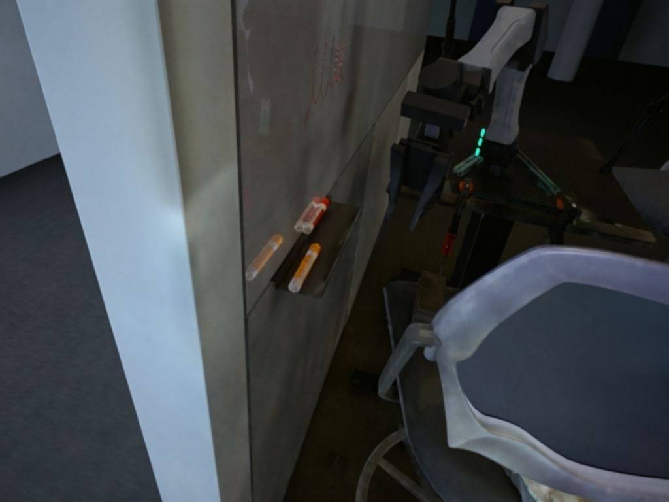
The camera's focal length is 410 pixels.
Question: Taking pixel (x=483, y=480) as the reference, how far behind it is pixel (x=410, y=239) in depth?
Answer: 191.6 cm

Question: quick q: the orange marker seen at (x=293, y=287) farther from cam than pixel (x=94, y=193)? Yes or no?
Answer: yes

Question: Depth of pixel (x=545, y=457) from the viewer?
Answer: 42.1 cm

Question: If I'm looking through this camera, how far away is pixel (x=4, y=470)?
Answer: 121.1 cm

